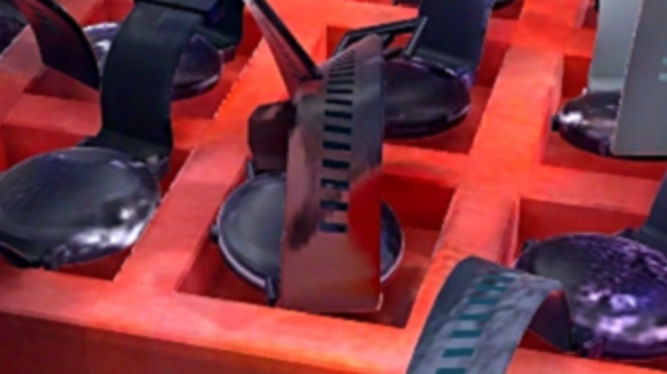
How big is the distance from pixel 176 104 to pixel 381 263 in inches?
4.44

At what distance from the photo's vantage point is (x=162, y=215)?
15.76 inches

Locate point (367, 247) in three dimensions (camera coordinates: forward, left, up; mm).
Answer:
(374, -8, -14)

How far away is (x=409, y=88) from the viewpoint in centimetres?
44.8

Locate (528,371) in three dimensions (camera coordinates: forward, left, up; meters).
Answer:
(0.352, -0.042, -0.039)

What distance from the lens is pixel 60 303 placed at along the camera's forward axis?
1.215 ft

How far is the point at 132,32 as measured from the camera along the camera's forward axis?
424 millimetres

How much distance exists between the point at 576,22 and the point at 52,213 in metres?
0.18

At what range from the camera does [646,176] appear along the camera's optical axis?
1.459ft

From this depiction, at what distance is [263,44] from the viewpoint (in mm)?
475

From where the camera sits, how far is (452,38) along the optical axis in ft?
1.55

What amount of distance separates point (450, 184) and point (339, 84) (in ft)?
0.13

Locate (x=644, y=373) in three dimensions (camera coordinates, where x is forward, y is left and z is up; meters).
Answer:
(0.352, -0.066, -0.040)

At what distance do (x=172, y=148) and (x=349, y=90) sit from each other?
0.175 ft

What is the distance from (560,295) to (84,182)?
12.7 cm

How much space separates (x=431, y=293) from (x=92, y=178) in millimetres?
92

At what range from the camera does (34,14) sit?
43.2 centimetres

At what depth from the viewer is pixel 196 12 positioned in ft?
1.39
